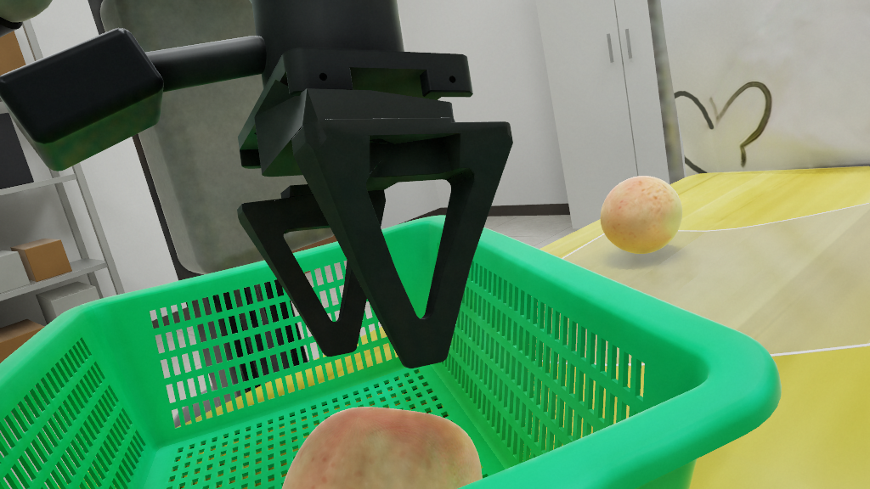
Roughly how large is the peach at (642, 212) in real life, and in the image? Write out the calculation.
Actual span ≈ 7.4 cm
Edge pixels: (629, 252), (654, 177)
Apparent span = √((654 - 629)² + (252 - 177)²) = 79 px
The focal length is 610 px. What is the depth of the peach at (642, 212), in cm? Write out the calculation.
Distance from the camera = focal length × actual span / apparent span = 610 × 7.4 / 79 = 57.1 cm
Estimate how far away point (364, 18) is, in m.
0.218
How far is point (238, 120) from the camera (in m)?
0.600
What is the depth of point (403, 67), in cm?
19.7
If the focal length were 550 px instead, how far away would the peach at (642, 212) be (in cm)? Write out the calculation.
Distance from the camera = focal length × actual span / apparent span = 550 × 7.4 / 79 = 51.5 cm
